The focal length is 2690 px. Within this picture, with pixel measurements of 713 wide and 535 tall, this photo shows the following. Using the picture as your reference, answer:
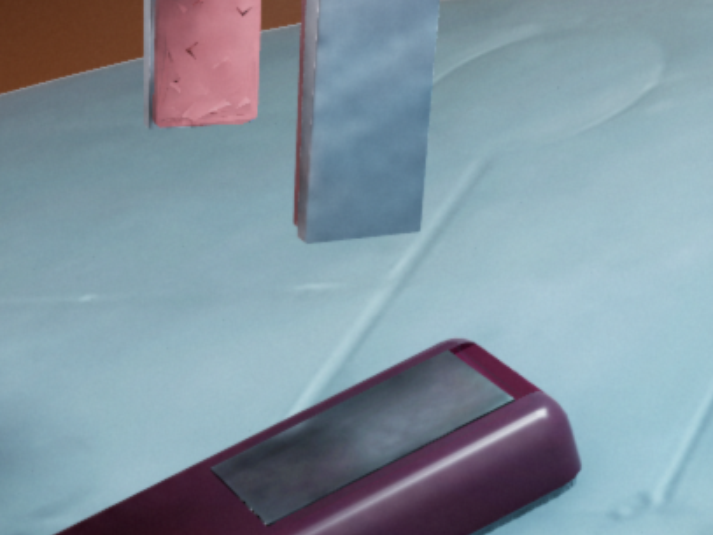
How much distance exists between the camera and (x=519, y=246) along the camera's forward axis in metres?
0.616

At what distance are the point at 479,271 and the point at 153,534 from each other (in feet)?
0.423

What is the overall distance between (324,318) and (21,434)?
2.89 inches

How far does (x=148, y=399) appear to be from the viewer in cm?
60.2

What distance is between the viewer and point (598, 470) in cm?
52.4

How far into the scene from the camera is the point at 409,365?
1.781ft

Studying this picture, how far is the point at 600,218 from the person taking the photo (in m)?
0.617

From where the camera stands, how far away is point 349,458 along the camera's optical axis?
0.516m

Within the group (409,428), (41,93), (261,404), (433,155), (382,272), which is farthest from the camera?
(41,93)

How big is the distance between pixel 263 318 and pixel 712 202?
0.106 m

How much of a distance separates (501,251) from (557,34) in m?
0.119

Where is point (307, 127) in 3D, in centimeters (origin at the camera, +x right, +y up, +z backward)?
(-0.8, 2.4, -45.5)

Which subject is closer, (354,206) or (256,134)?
(354,206)

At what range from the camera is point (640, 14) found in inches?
28.10

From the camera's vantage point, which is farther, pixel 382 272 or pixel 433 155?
pixel 433 155

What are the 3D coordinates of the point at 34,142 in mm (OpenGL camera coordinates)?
(-90, 35, -754)

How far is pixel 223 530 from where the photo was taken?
0.507 meters
